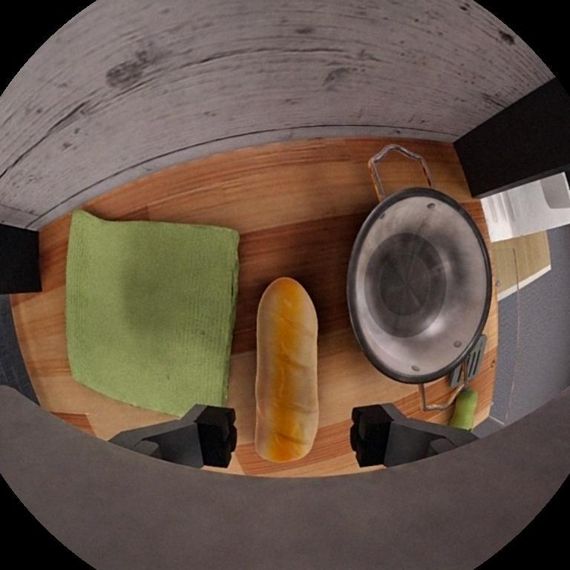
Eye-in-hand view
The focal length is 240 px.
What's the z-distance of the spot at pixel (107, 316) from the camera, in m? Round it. The spot at pixel (107, 316) sits about 0.10 m away.
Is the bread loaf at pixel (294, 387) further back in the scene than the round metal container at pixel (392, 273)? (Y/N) N
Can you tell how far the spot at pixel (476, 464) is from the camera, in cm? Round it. Depth: 2 cm.
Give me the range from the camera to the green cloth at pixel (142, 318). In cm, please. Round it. I'd say 11 cm.
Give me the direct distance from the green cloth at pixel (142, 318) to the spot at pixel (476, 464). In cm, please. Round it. Roughly 14 cm.
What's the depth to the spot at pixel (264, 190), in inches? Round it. 5 in from the camera.
